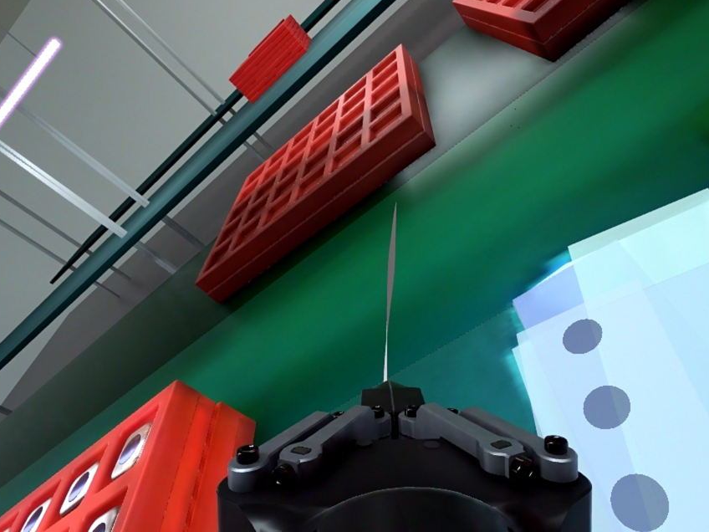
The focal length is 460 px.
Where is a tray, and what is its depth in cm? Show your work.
Position in the image: (282, 203)
Opposite edges: (201, 269), (414, 84)
Apparent size = sqrt((414 - 201)**2 + (269 - 84)**2) = 282 px
Physical size ~ 47.9 cm
Depth = focal length * physical size / apparent size = 460 * 47.9 / 282 = 78.1 cm
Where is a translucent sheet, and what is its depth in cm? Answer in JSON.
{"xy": [600, 264], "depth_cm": 31.2}
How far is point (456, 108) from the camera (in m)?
0.664
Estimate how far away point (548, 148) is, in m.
0.449
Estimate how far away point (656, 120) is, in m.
0.374
